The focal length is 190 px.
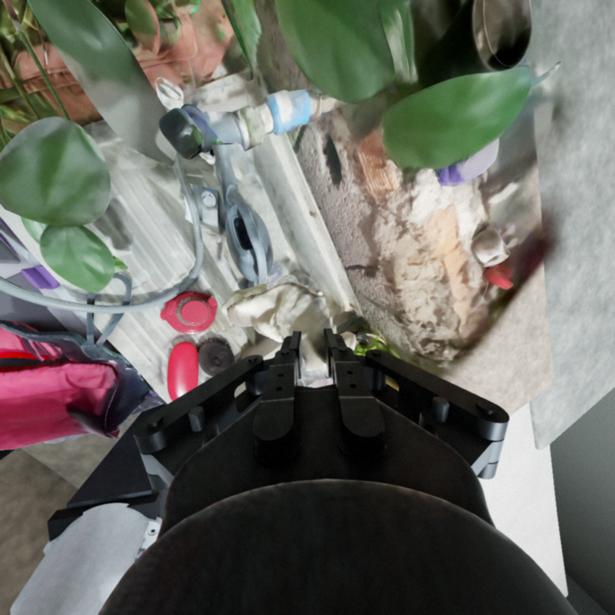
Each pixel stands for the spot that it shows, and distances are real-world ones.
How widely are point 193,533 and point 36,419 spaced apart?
0.665 metres

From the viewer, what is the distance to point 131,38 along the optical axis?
23.5cm

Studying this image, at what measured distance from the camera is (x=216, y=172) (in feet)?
1.717

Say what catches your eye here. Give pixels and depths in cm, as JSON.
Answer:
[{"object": "grey hose", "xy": [31, 296], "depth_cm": 28.6}, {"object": "red scrub brush", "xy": [178, 375], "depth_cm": 39.7}, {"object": "cream rag", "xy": [295, 298], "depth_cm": 16.5}]

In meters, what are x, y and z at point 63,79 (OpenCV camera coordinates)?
(-0.302, -0.282, 0.235)

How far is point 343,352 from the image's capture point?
4.36 inches

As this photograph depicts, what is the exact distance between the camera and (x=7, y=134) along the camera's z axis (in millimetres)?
218

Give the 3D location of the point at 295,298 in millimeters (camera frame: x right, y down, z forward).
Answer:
(-11, -8, 165)

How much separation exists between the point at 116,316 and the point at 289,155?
0.462 metres

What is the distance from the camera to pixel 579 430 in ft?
2.200

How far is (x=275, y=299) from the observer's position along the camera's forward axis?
18.3 centimetres

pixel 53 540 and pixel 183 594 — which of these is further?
pixel 53 540

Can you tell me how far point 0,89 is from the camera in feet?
0.723

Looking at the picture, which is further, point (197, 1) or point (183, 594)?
point (197, 1)

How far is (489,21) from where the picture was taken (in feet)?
0.517

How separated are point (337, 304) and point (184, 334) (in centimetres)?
38.1

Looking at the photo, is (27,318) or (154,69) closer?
(154,69)

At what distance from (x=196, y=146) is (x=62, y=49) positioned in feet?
0.262
